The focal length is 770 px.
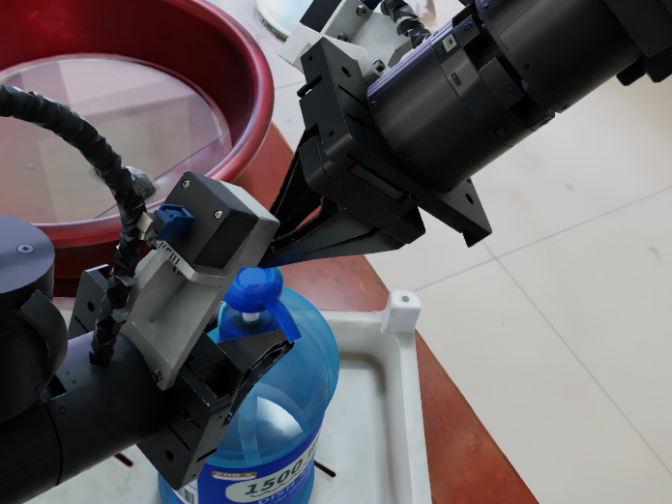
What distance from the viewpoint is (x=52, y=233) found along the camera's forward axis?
0.591m

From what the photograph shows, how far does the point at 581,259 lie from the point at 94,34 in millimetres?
990

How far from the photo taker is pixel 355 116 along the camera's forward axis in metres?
0.298

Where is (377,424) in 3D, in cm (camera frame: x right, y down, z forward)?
(3.5, 14.4, 64.8)

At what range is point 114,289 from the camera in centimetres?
32.0

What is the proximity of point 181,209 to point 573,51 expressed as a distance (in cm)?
16.3

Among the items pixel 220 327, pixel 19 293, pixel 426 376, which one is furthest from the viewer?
pixel 426 376

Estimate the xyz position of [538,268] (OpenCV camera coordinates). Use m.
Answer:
(0.375, 0.030, 1.437)

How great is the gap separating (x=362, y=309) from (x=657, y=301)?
890 millimetres

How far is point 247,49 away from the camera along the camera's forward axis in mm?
758

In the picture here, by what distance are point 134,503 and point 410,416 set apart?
0.222 m

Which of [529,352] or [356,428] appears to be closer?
[356,428]

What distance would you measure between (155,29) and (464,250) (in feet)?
2.584

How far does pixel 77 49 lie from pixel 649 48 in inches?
28.69

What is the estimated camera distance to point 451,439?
0.662m

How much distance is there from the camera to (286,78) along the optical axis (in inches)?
66.29

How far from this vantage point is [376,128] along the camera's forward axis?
12.18 inches

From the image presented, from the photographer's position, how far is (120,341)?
35.1cm

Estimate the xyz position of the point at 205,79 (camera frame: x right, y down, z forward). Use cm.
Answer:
(-14.0, -18.5, 82.8)

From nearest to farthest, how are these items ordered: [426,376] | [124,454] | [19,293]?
1. [19,293]
2. [124,454]
3. [426,376]

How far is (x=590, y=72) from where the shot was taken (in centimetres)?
28.4

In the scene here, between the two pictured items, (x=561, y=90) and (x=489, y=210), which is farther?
(x=489, y=210)

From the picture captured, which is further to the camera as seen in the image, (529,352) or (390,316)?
(529,352)
